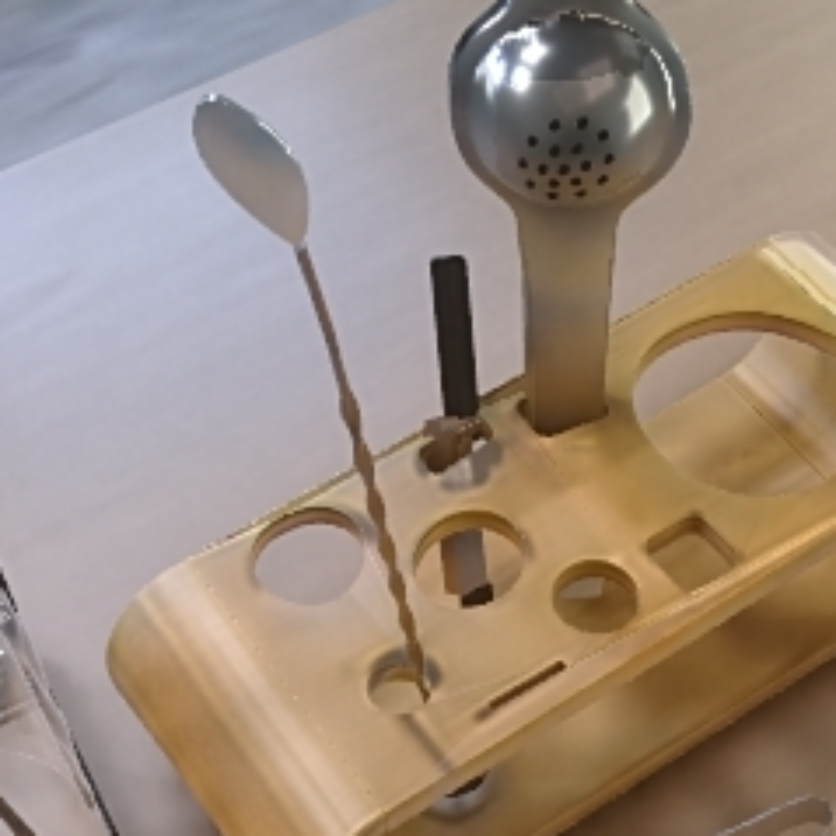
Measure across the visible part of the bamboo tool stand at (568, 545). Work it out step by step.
Actual size ≈ 12.1 cm
Edge pixels: (479, 406), (695, 745)
Size in pixels = sqrt((695 - 479)^2 + (745 - 406)^2) = 402 px
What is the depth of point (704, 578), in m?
0.521
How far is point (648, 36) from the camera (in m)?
0.411
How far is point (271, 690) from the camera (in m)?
0.425
